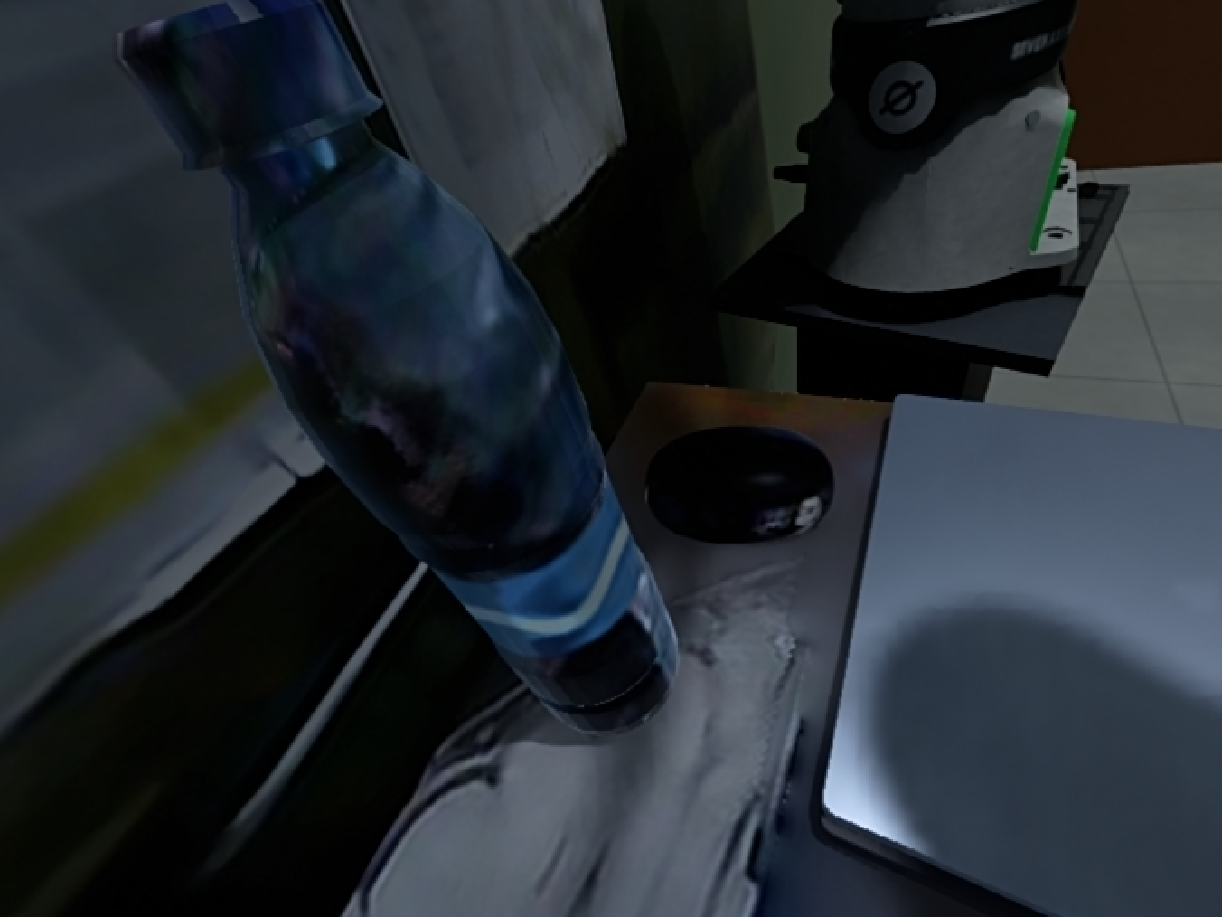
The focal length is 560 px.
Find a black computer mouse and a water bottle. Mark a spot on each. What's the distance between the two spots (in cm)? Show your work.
Black computer mouse: pixel (709, 507), depth ≈ 26.5 cm
Water bottle: pixel (413, 391), depth ≈ 10.4 cm
Gap in the image plane ≈ 8.8 cm
Depth gap = 26.5 − 10.4 = 16.1 cm
Straight-line distance = √(gap in the image plane² + depth gap²) = √(8.8² + 16.1²) = 18.3 cm
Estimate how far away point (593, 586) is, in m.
0.16
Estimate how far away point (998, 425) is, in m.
0.28
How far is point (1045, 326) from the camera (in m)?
0.34
